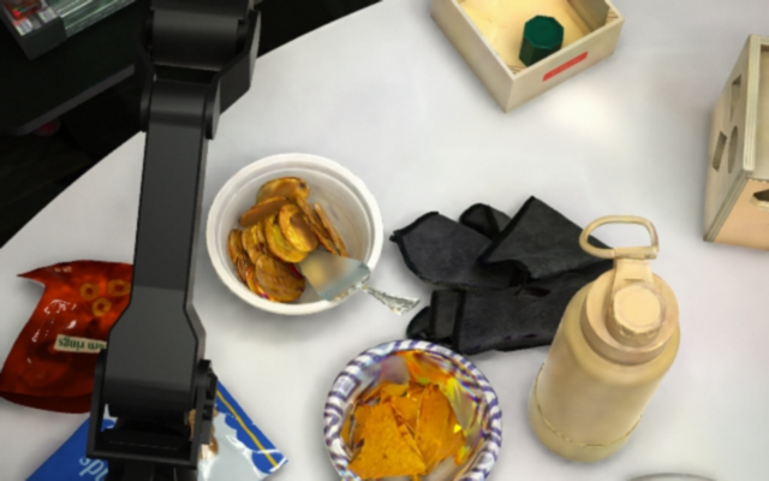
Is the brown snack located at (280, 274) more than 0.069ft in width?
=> yes
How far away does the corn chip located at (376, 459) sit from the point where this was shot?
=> 4.1ft
